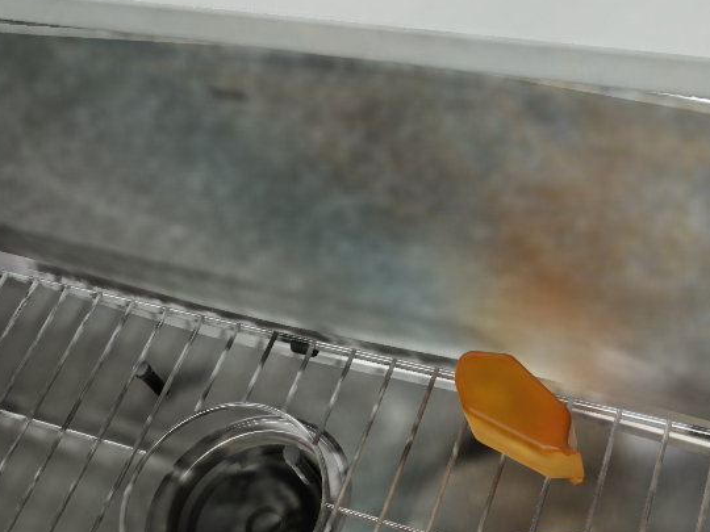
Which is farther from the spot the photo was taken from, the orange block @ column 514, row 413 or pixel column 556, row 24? the orange block @ column 514, row 413
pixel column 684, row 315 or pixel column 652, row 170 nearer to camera pixel column 652, row 170
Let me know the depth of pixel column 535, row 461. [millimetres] 446 mm
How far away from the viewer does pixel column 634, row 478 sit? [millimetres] 485 mm
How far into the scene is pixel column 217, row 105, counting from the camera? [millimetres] 455 mm
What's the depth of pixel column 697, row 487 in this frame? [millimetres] 474 mm
